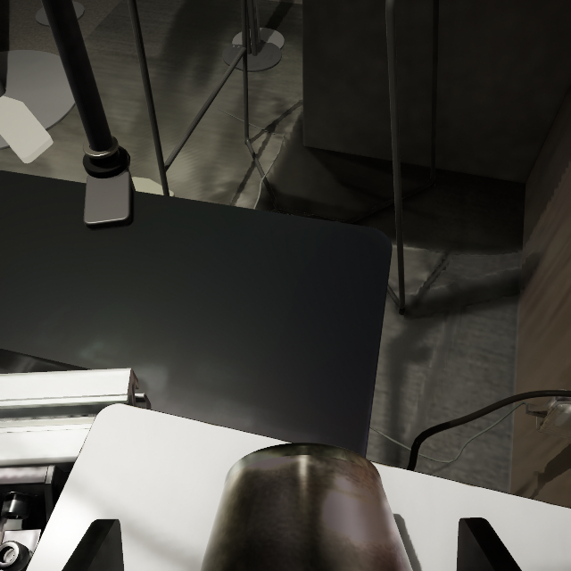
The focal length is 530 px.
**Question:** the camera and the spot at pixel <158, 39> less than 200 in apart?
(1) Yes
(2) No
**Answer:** (1) Yes

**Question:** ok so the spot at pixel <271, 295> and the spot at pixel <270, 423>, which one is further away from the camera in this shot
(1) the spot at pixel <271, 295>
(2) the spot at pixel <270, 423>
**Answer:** (1) the spot at pixel <271, 295>

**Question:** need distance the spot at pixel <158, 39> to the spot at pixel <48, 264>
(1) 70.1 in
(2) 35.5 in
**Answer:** (1) 70.1 in

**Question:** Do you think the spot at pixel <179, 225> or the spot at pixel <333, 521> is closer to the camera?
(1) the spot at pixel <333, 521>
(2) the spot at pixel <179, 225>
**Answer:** (1) the spot at pixel <333, 521>

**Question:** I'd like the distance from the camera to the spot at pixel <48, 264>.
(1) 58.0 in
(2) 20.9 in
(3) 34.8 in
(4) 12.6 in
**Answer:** (4) 12.6 in

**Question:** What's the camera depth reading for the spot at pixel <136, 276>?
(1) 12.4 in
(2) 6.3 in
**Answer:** (1) 12.4 in

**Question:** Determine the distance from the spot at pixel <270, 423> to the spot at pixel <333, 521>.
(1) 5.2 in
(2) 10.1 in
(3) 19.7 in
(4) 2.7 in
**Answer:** (1) 5.2 in

